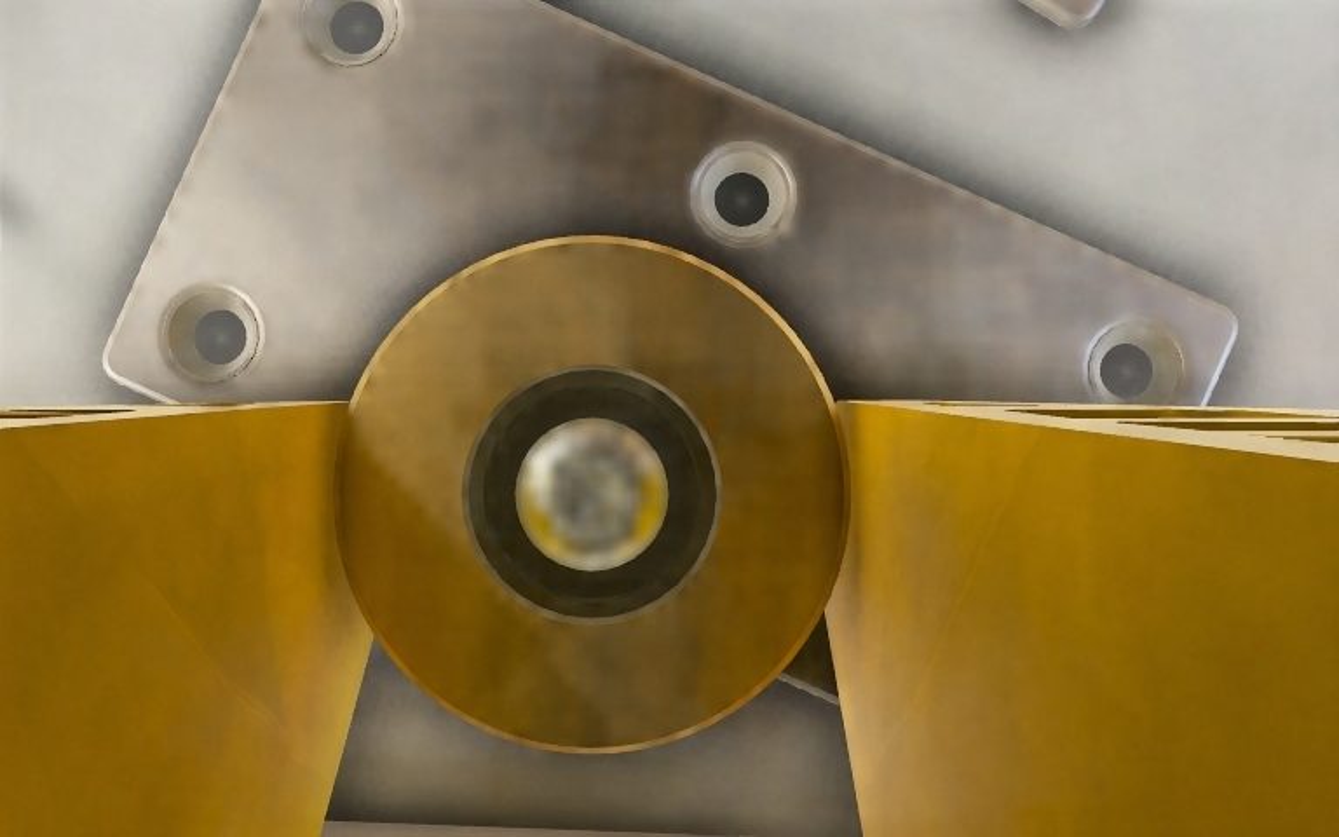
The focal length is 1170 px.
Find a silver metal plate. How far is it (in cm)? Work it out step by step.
Pixel: (368, 224)
Edge pixels: (495, 735), (775, 106)
Size in pixels = √((775 − 495)² + (735 − 106)²) = 689 px
True size ≈ 4.6 cm
Distance from the camera = focal length × true size ÷ size in pixels = 1170 × 4.6 ÷ 689 = 7.8 cm
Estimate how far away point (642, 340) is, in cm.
7.0
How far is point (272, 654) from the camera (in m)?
0.06
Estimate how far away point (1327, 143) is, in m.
0.09
